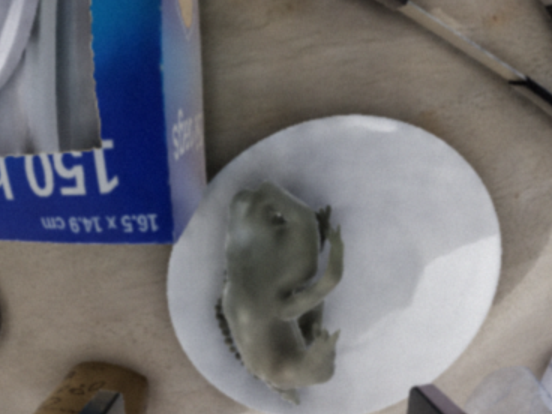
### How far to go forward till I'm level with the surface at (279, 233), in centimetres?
about 4.9 centimetres

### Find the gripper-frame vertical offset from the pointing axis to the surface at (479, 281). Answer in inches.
0.8 inches up

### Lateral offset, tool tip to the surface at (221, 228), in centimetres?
1.8 centimetres to the left

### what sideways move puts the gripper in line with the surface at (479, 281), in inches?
4.9 inches to the right

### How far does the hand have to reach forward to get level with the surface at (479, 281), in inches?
about 2.9 inches

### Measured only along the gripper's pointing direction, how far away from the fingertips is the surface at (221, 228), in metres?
about 0.072 metres

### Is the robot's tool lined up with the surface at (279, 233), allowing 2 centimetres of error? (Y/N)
N

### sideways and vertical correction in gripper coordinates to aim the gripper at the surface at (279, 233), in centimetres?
0.8 centimetres to the right; 5.3 centimetres up

